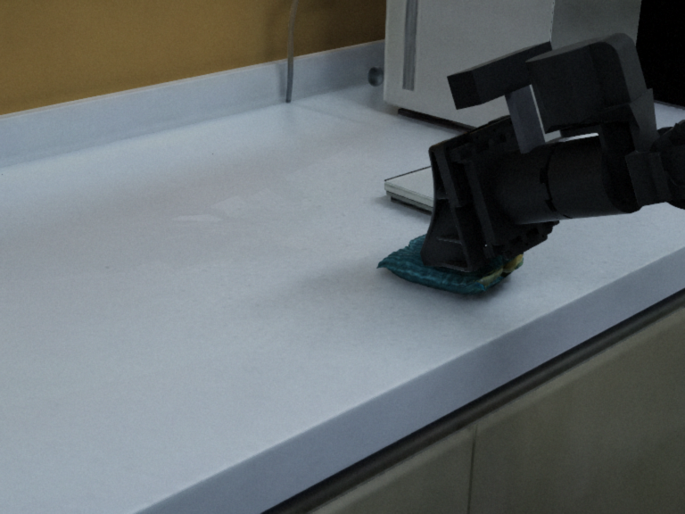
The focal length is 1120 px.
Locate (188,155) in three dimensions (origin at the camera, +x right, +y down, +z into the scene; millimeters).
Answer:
(-170, -112, 1237)

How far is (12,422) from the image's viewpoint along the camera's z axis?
2.389ft

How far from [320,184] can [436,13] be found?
281mm

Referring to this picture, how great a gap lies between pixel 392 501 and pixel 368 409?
112 millimetres

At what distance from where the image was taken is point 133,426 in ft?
2.385

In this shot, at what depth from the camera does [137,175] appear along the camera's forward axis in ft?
3.852

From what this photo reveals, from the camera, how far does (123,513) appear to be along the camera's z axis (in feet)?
2.105

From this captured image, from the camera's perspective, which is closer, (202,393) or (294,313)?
(202,393)

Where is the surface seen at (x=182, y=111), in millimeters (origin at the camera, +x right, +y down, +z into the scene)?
(-192, -174, 1344)

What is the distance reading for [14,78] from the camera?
1.195 metres

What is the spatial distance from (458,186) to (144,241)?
1.039 ft

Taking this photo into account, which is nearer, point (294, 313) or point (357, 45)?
point (294, 313)

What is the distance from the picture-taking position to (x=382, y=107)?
1431mm

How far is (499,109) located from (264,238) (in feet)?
1.259

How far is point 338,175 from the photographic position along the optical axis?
118.7cm

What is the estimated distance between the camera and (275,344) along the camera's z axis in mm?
835
